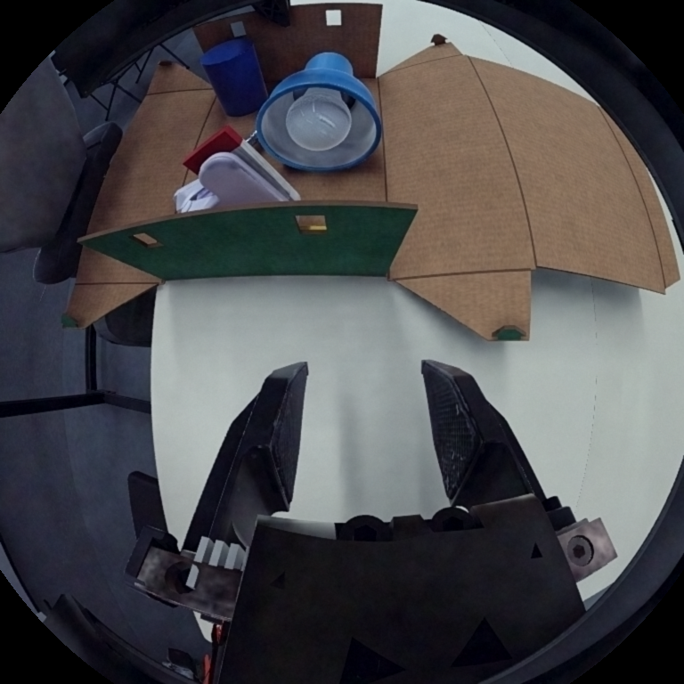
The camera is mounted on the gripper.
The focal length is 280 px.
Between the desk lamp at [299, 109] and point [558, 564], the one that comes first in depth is point [558, 564].
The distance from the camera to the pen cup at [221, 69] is 14.6 cm.
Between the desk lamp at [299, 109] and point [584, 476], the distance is 39.7 cm.
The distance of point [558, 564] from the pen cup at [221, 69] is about 31.4 cm.
